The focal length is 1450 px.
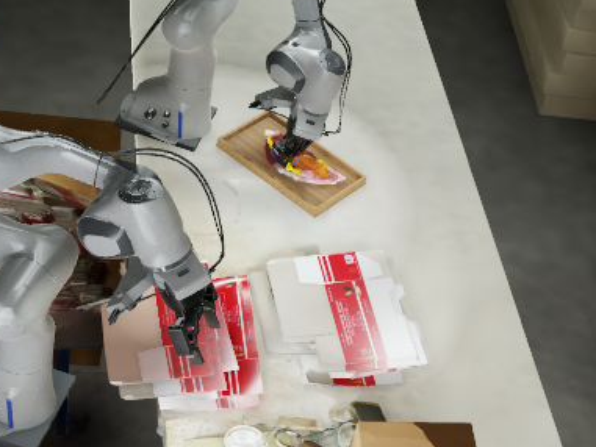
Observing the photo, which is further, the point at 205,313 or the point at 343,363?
the point at 343,363

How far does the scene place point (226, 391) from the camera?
2965 mm

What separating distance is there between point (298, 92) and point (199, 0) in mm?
303

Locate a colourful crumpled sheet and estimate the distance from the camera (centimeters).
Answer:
[324, 174], 348.4 centimeters

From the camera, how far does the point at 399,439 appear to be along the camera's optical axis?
2.770 m

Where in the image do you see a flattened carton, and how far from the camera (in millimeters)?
[247,354], 3029 millimeters

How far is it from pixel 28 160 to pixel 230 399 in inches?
30.28

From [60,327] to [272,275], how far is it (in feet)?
2.008

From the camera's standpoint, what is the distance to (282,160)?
3.417 metres

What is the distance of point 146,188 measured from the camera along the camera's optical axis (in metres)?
2.342

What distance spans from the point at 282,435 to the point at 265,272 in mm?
446

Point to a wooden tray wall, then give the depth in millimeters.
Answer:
(266, 178), 3457 millimeters

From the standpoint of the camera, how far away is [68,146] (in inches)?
97.16

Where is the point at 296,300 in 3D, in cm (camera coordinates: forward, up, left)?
(314.6, -16.7, 0.3)

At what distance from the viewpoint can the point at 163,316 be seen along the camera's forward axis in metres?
3.061

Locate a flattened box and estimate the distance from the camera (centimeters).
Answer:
(308, 307), 313.5 centimeters

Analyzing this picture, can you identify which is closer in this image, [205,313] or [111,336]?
[205,313]

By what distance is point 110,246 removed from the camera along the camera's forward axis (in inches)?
93.58

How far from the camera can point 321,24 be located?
10.845 ft

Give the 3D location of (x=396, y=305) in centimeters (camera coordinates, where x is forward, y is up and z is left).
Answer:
(316.8, -17.9, -21.5)
